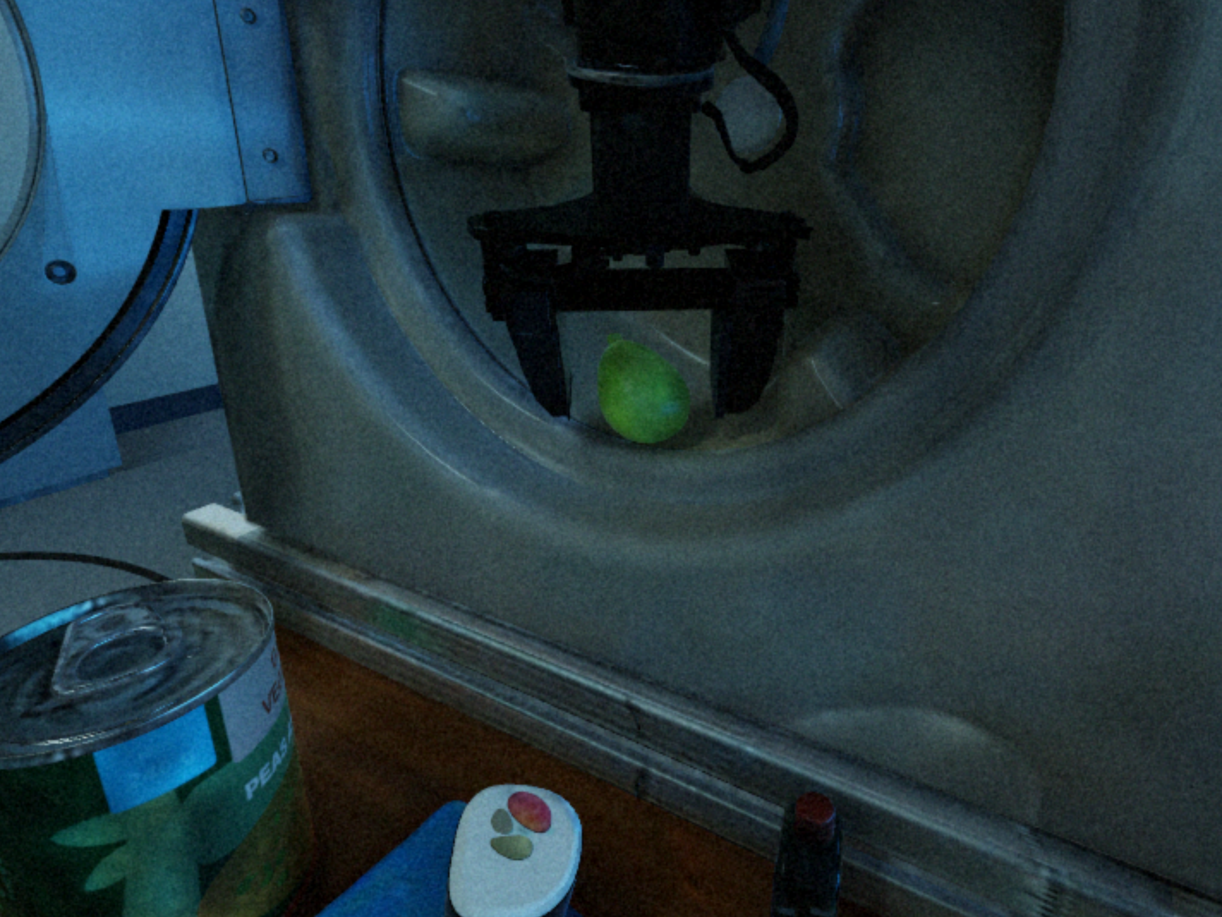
Judging by the image, how wide do you think the lime-green toy @ (625, 376) is? Tell me briefly.
About 3.4 cm across.
I'm wondering how far the toy sushi roll @ (507, 835) is from the small black bottle @ (797, 904). Tell me briefly.
About 7.1 cm.
When you look at this photo, can you tell me which of the two, the lime-green toy @ (625, 376) or the small black bottle @ (797, 904), is positioned farther away from the camera that took it? Tell me briefly.
Looks like the lime-green toy.
